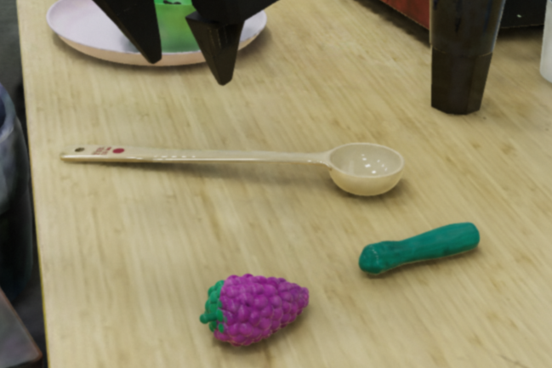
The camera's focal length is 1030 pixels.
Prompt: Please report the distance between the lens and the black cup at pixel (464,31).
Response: About 991 mm.

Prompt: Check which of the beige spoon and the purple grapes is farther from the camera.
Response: The beige spoon.

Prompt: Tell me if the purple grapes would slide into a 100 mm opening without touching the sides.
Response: Yes.

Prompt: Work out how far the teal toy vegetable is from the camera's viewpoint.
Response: About 793 mm.

